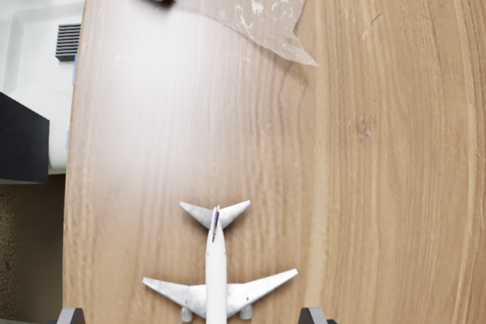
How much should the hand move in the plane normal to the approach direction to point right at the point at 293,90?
Right 9 centimetres; up 6 centimetres
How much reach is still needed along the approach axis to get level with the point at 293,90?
21 centimetres
